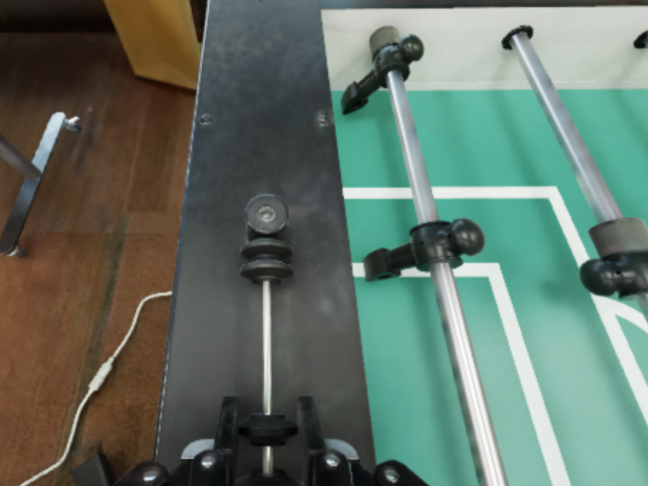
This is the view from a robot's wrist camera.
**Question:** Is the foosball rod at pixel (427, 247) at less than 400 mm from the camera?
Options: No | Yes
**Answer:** Yes

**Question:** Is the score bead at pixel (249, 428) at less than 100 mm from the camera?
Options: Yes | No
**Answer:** No

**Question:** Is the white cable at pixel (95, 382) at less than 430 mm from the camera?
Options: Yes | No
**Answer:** No

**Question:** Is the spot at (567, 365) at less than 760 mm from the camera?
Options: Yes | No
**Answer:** Yes

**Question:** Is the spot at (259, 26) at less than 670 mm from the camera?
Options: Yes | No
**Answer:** Yes

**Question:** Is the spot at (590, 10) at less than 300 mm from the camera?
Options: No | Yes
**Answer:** No

